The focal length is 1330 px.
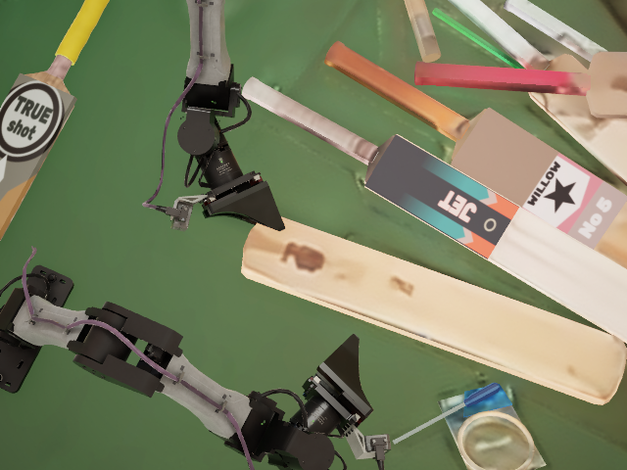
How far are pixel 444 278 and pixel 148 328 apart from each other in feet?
1.767

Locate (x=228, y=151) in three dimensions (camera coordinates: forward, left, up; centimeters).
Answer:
(208.4, 13.2, 13.1)

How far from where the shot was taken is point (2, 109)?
2182 mm

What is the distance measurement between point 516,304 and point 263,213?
41.8 centimetres

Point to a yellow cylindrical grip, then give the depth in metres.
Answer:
(80, 36), 2.218 metres

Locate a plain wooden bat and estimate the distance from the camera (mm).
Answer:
[544,345], 2044 mm

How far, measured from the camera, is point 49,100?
7.164 feet

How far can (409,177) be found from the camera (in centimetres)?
212.7

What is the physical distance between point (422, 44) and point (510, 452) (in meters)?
0.679

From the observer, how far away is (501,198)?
2104mm

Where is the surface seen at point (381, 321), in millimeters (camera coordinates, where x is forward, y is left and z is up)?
(2053, -105, -133)

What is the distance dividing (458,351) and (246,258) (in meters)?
0.357

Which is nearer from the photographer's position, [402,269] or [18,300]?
[18,300]

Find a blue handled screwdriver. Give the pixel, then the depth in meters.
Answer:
(474, 397), 2.030 meters

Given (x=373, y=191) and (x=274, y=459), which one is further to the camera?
(x=373, y=191)

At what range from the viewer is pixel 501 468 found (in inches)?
79.44

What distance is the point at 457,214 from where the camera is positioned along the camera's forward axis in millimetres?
2110

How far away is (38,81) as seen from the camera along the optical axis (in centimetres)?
219.4

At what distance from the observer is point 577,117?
7.068ft
